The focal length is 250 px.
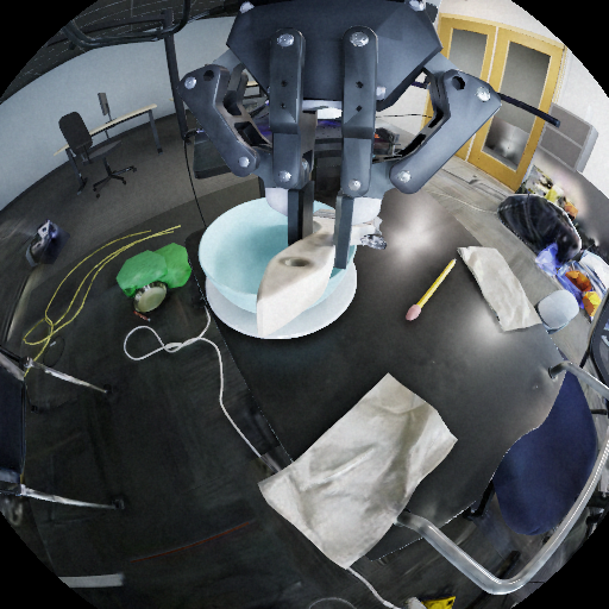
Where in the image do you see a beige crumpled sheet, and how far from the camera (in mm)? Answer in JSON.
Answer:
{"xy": [366, 443], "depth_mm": 196}

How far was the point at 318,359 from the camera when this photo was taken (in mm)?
253

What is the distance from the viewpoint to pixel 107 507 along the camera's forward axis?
1.656ft

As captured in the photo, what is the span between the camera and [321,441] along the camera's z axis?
7.73 inches

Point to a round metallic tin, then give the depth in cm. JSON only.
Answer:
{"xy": [148, 297], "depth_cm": 118.2}

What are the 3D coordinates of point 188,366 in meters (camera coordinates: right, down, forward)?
(-0.487, 0.262, 0.967)

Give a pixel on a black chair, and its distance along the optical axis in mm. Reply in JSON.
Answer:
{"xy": [117, 503], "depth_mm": 551}

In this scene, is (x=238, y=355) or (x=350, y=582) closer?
(x=238, y=355)

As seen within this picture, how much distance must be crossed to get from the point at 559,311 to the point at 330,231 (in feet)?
2.145

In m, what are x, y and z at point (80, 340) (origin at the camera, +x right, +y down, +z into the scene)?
(-1.241, 0.201, 1.007)

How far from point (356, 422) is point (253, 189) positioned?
1.962 m

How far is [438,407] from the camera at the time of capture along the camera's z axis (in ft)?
0.716

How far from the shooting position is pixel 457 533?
1.772ft

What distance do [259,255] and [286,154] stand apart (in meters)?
0.251

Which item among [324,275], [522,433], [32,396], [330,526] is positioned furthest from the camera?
[32,396]

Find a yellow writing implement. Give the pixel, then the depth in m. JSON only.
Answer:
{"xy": [414, 311], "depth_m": 0.273}

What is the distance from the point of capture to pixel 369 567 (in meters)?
0.505

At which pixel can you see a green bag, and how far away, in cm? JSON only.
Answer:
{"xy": [139, 272], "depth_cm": 121.8}

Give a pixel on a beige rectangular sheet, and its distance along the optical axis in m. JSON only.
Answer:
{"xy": [512, 305], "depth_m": 0.291}

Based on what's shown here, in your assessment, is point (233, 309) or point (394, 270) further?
point (394, 270)

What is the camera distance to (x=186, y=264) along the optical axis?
4.194 feet

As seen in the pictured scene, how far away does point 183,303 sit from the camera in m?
1.162
